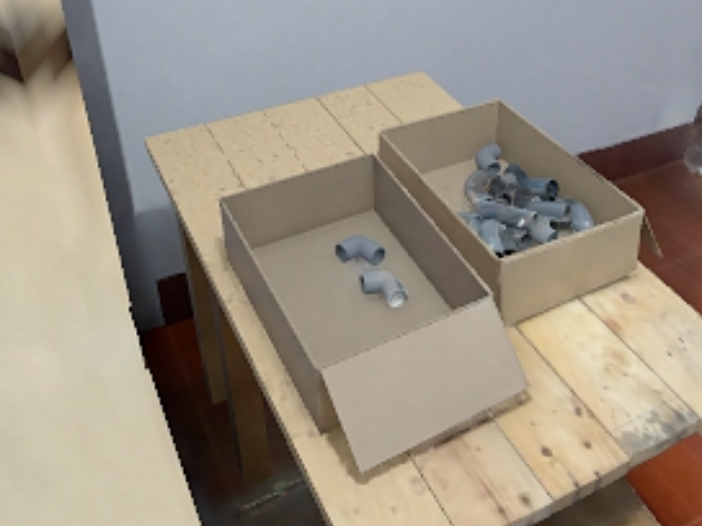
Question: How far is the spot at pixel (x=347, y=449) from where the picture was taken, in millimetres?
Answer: 846 mm

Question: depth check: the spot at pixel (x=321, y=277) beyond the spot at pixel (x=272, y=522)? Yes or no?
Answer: no

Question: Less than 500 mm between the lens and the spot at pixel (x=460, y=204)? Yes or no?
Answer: no

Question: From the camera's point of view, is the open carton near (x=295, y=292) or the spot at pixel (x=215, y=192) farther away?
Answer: the spot at pixel (x=215, y=192)

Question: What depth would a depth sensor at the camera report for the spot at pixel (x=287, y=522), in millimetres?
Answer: 1427 mm

